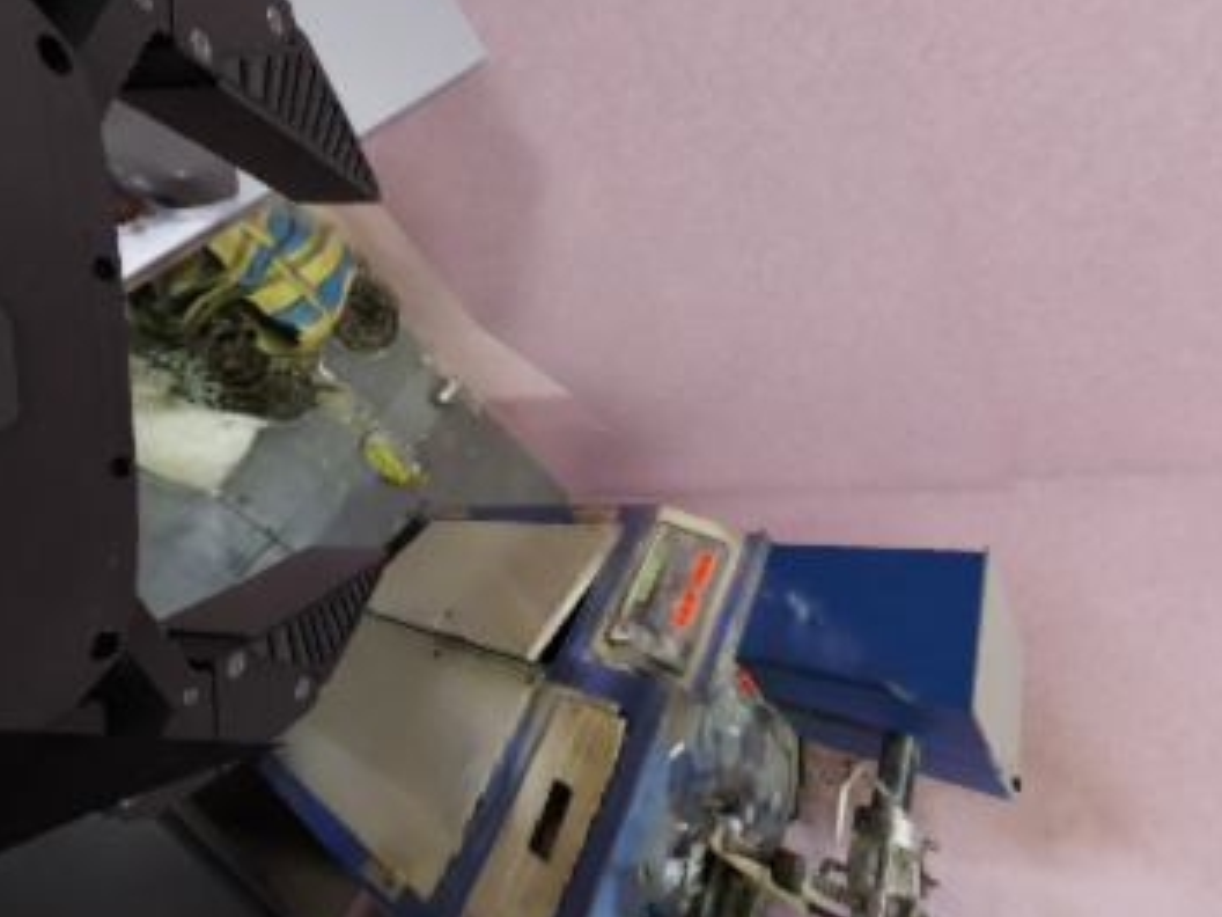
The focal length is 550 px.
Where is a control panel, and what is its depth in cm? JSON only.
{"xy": [671, 560], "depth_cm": 71.4}
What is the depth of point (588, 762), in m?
0.555
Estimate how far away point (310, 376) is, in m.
1.076
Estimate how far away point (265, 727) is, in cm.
12.4
